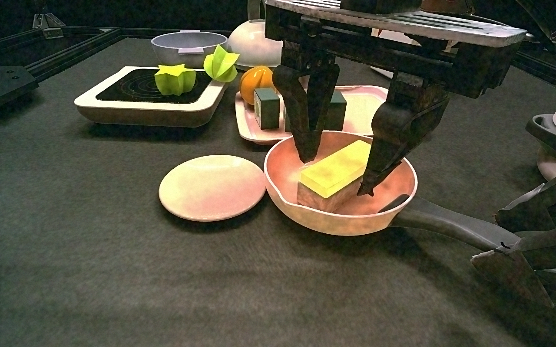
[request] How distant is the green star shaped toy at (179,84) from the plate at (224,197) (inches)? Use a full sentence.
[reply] The plate at (224,197) and the green star shaped toy at (179,84) are 5.9 inches apart.
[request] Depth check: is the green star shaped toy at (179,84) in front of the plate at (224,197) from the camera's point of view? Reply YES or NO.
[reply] NO
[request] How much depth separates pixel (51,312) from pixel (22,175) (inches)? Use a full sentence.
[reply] Measured from the camera, pixel (22,175) sits behind pixel (51,312) by 4.0 inches.
